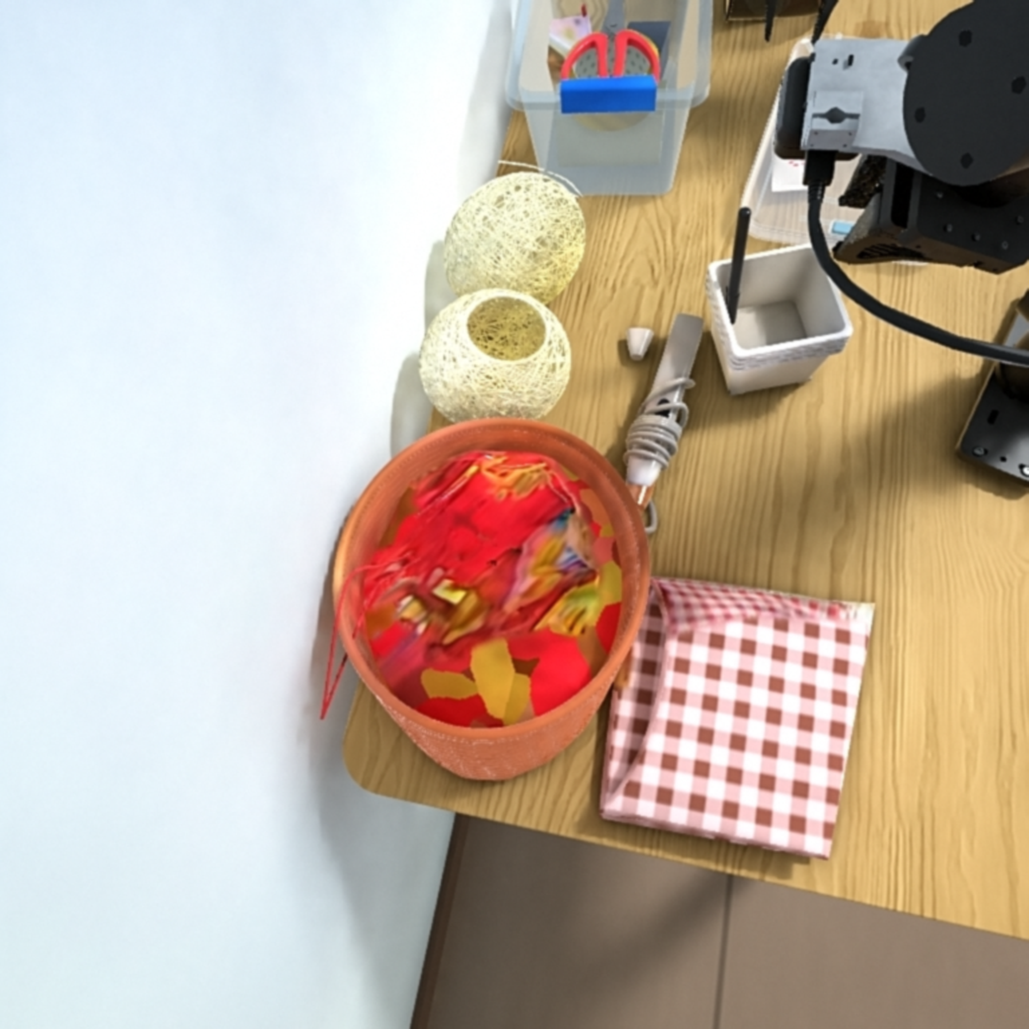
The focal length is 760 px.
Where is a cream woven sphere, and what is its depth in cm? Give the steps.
Pixel: (555, 385)
Endpoints: (419, 357), (570, 352)
Apparent size = √((570 - 419)² + (357 - 352)²) = 151 px
Actual size ≈ 12.8 cm
Depth = focal length · actual size / apparent size = 760 · 12.8 / 151 = 64.4 cm
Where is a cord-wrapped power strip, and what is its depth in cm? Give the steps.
Pixel: (654, 426)
Endpoints: (636, 414), (683, 427)
Apparent size = √((683 - 636)² + (427 - 414)²) = 49 px
Actual size ≈ 4.5 cm
Depth = focal length · actual size / apparent size = 760 · 4.5 / 49 = 69.8 cm
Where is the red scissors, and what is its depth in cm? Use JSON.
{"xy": [635, 39], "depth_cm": 72.0}
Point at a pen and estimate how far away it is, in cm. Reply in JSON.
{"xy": [744, 216], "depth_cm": 57.7}
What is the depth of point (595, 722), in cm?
61.2
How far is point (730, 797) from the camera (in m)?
0.54
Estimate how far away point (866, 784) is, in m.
0.57
